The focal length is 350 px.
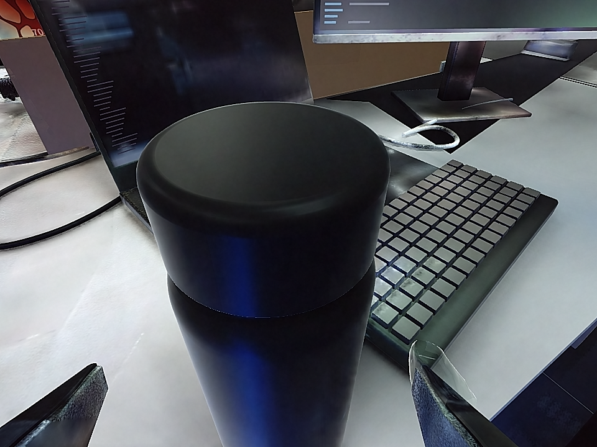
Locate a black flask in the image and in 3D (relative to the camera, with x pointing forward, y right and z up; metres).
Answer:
[289, 347], at (0.094, -0.002, -0.034)

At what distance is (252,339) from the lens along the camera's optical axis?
0.093 metres

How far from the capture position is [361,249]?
3.44 inches

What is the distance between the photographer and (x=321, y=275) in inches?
3.24

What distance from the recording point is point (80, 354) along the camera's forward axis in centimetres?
27.9

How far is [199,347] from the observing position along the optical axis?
104 millimetres

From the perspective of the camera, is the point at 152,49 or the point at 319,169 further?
the point at 152,49

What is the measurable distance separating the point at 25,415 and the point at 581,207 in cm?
55.2

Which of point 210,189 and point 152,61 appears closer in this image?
point 210,189

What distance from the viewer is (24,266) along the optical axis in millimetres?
355

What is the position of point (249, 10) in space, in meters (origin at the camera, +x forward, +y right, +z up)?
(0.488, -0.068, 0.298)

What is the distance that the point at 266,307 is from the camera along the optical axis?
0.085 m

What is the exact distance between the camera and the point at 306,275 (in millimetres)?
80

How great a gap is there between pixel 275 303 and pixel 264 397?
44 mm

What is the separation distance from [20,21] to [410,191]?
532 mm

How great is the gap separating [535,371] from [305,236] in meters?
0.289

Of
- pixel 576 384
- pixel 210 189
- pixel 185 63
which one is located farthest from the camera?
pixel 576 384

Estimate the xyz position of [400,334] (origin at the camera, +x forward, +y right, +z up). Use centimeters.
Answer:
(25.9, 7.6, -8.3)
